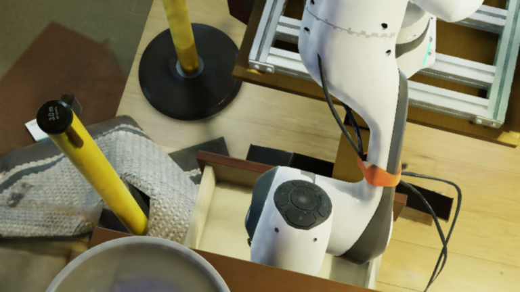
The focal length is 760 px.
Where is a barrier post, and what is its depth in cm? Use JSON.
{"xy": [179, 59], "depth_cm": 235.1}
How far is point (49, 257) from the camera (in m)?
2.307
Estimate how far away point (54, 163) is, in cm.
232.5
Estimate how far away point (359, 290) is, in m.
0.784
